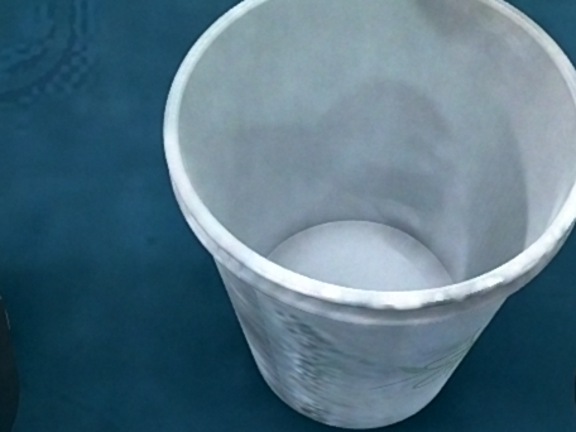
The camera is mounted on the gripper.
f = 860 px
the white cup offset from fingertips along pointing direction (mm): 78
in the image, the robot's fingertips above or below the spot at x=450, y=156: below
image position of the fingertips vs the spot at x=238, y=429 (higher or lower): higher
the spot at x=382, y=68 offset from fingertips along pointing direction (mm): 70
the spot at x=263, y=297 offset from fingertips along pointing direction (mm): 15
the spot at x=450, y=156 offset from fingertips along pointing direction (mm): 69
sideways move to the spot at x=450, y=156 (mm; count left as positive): -36
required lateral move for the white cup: right
